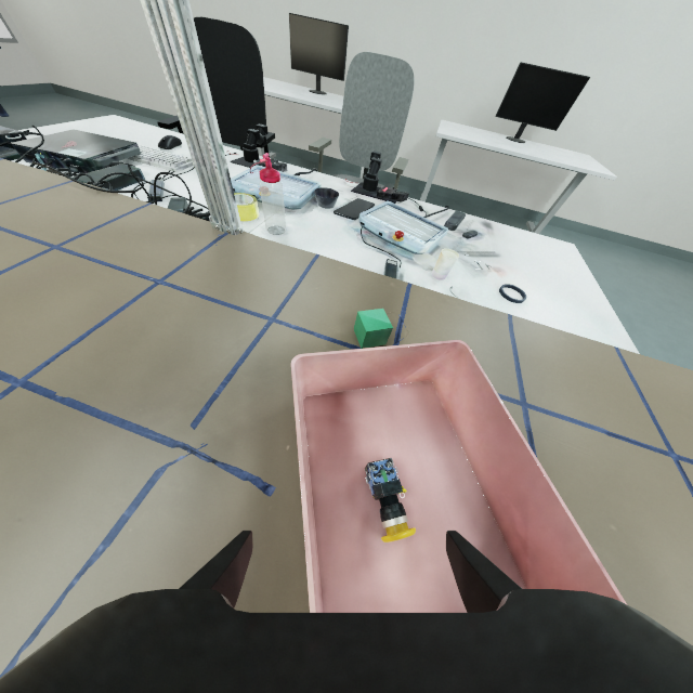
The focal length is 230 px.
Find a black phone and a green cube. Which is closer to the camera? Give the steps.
Black phone: pixel (358, 205), depth ~ 94.9 cm
Green cube: pixel (374, 321), depth ~ 40.0 cm
Depths: 40.0 < 94.9
Closer: green cube
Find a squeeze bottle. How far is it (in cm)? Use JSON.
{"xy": [274, 196], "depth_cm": 66.2}
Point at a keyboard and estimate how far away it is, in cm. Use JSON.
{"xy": [173, 160], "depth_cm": 94.4}
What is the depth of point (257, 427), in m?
0.32
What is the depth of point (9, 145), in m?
0.85
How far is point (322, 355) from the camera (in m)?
0.28
